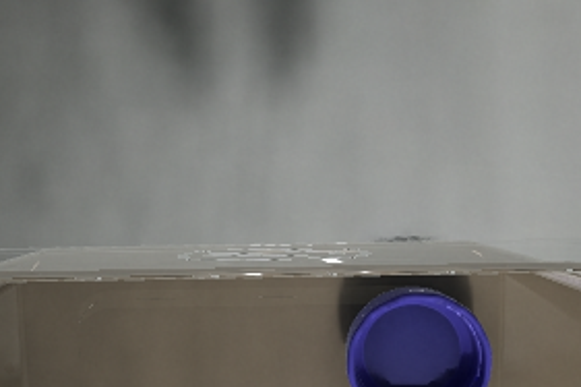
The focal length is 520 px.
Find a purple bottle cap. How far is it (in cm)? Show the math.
Pixel: (426, 367)
Opposite edges: (345, 359), (492, 359)
Size in the image = 492 - 345 = 147 px
True size: about 4.0 cm
Distance from the camera = focal length * true size / size in the image = 520 * 4.0 / 147 = 14.1 cm
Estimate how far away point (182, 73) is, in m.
0.15
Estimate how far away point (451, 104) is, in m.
0.15
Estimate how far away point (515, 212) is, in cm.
15.1
